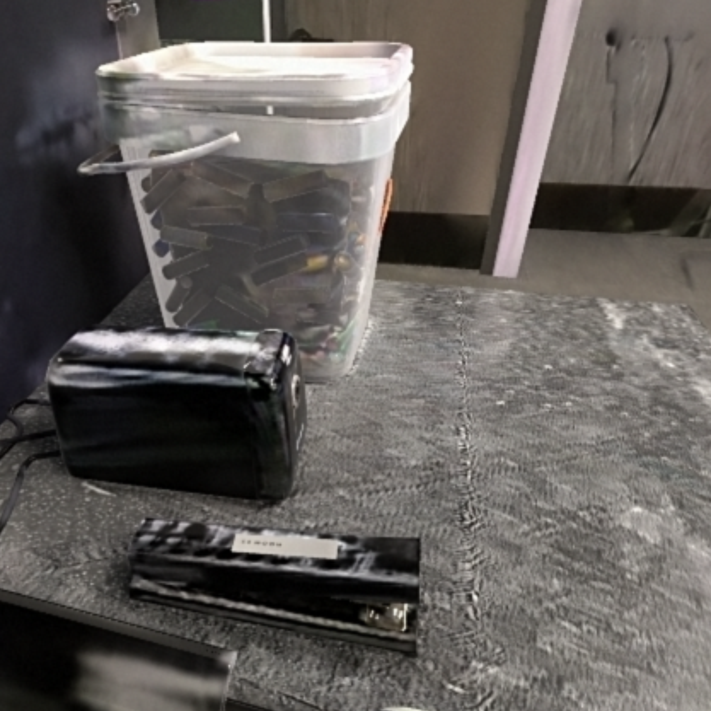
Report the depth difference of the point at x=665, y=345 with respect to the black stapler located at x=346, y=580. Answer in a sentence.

The difference in camera distance, the point at x=665, y=345 minus the black stapler located at x=346, y=580, is 307 millimeters.

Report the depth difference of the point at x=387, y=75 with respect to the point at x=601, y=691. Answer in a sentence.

The difference in camera distance, the point at x=387, y=75 minus the point at x=601, y=691, is 73 millimeters.

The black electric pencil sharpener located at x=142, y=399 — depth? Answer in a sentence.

In this image, the depth of the black electric pencil sharpener located at x=142, y=399 is roughly 351 millimeters.

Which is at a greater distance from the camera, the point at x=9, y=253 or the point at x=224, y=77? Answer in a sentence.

Checking the point at x=9, y=253 against the point at x=224, y=77, the farther from the camera turns out to be the point at x=9, y=253.

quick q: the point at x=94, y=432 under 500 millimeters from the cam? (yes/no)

Yes.

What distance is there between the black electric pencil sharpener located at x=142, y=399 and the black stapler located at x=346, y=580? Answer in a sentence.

Going straight from the black electric pencil sharpener located at x=142, y=399 to the black stapler located at x=346, y=580 covers 170 millimeters.

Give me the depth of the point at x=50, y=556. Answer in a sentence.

The distance from the camera to the point at x=50, y=556 comes out to 337 millimeters.

